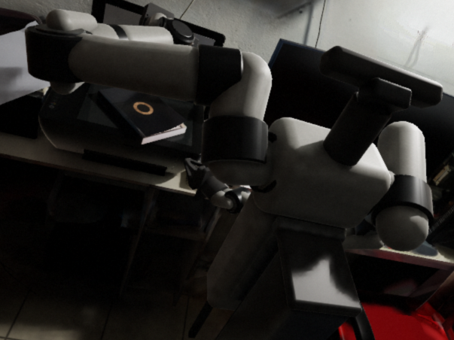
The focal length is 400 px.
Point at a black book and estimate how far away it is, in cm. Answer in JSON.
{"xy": [130, 105], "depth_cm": 112.7}
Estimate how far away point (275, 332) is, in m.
0.570
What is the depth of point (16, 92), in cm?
102.5
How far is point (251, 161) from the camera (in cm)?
54.0
